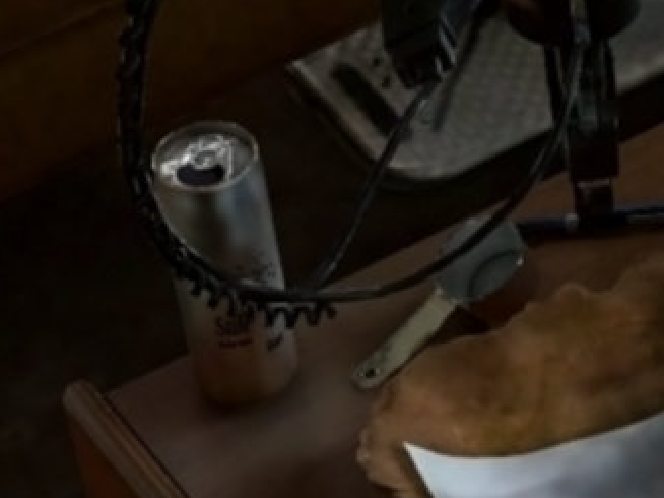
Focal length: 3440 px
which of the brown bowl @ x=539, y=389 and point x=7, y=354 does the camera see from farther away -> Point x=7, y=354 is the farther one.
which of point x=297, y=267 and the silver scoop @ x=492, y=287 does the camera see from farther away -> Point x=297, y=267 is the farther one.
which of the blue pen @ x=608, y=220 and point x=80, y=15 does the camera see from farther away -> Point x=80, y=15 is the farther one.
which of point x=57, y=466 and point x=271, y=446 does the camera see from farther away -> Point x=57, y=466 is the farther one.
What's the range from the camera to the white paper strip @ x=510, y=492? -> It's 1.75 metres away.
